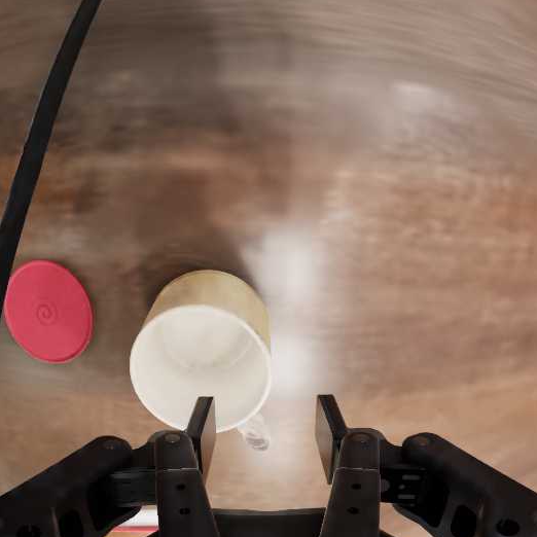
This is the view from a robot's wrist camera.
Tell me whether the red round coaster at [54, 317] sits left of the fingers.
yep
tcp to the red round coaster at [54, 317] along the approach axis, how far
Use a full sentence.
The forward offset of the red round coaster at [54, 317] from the gripper's fingertips along the gripper's pointing direction is 11.2 cm.
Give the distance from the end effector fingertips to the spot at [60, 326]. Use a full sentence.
From the fingertips, the distance to the spot at [60, 326] comes to 20.1 cm.
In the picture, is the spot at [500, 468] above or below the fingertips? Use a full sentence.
In the picture, the spot at [500, 468] is below the fingertips.
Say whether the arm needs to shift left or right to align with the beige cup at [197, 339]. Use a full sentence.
Horizontally, the beige cup at [197, 339] is offset from the gripper to the left.
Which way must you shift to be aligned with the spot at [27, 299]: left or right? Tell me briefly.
The spot at [27, 299] lies to the gripper's left.
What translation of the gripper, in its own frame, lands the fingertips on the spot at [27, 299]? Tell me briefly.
It's 19.7 cm left, 2.7 cm up and 10.8 cm forward.
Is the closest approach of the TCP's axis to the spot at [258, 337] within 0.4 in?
nope
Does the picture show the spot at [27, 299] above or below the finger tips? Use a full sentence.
The spot at [27, 299] appears above the finger tips in the picture.
